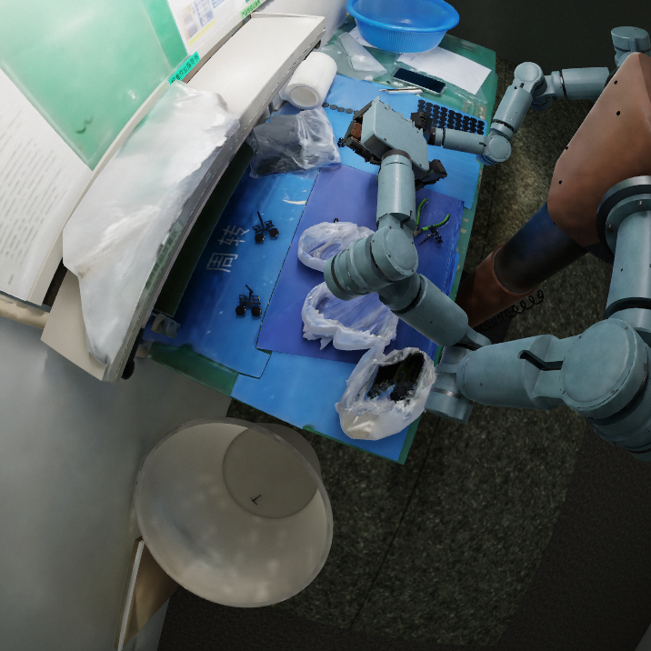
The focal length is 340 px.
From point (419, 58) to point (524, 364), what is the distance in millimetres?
1162

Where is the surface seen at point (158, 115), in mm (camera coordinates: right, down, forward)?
(-254, -318, 413)

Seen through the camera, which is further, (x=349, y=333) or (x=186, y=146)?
(x=349, y=333)

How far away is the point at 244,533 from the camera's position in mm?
1254

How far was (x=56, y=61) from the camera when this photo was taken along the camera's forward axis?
0.771ft

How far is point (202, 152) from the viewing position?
412 mm

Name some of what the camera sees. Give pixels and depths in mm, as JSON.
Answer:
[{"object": "blue plastic basin", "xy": [412, 19], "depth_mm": 960}, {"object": "clear plastic bag", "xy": [292, 147], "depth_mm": 772}, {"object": "round container", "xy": [246, 560], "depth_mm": 1041}, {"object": "translucent plastic sheeting", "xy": [193, 125], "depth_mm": 417}]

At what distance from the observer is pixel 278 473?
1.508 m

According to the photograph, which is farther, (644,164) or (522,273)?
(522,273)

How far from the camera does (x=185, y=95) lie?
43.1 centimetres

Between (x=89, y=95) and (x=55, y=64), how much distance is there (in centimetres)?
8.0

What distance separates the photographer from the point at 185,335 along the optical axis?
72.7cm

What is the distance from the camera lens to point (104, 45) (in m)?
0.284

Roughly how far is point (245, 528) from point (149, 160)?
4.719 ft

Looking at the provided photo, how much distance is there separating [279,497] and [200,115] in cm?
154.4

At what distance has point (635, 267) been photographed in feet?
0.816

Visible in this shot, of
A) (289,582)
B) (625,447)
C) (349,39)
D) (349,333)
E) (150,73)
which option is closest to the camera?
(625,447)

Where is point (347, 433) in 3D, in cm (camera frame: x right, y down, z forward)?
(4.2, 20.5, 63.3)
